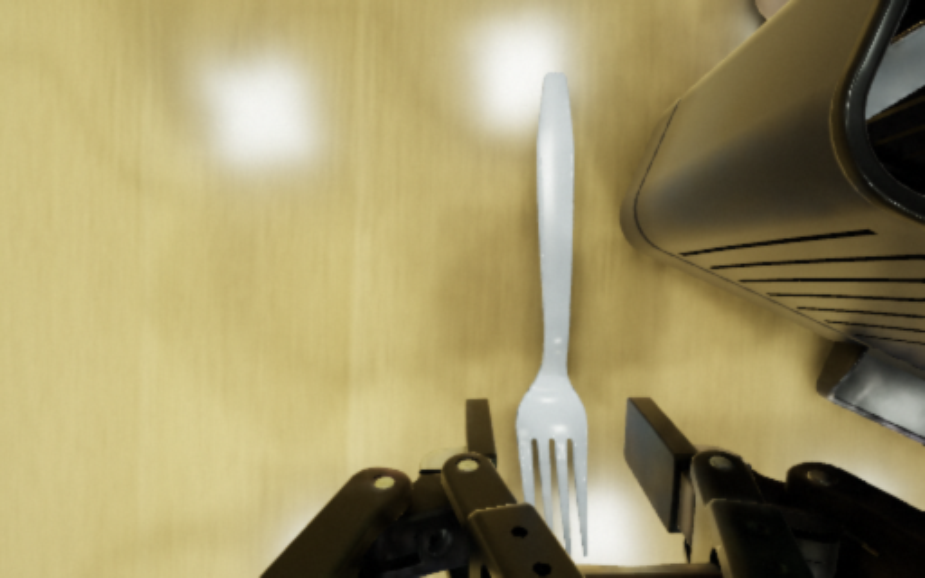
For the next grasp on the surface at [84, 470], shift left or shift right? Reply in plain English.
For the surface at [84, 470], it's left.
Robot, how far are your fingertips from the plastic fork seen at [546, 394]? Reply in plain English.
The fingertips are 0.8 inches from the plastic fork seen at [546, 394].
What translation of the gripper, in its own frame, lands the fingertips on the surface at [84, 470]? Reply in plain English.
Measured from the fingertips in the gripper frame, the surface at [84, 470] lies 6.5 inches to the left, 1.1 inches down and 0.8 inches forward.
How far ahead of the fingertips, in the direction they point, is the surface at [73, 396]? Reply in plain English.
1.0 inches in the pointing direction.
